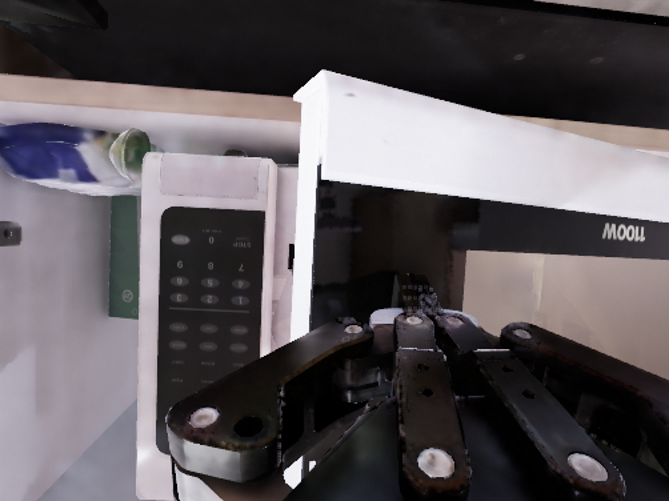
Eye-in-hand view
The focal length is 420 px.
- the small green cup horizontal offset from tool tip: 20 cm left
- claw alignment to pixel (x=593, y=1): 13 cm right, 13 cm up
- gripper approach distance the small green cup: 21 cm
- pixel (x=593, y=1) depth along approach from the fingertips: 14 cm
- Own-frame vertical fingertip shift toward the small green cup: up
